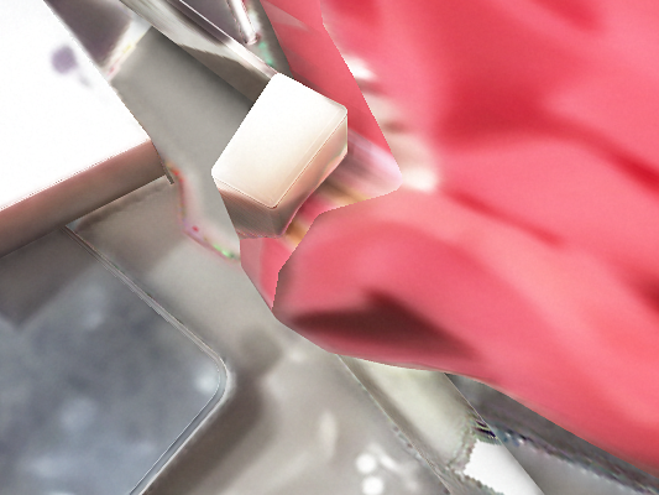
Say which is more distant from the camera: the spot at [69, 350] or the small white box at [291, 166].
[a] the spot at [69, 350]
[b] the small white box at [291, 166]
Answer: [a]
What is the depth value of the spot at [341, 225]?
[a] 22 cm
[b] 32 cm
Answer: [a]
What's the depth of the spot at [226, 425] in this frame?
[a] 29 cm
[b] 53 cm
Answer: [a]
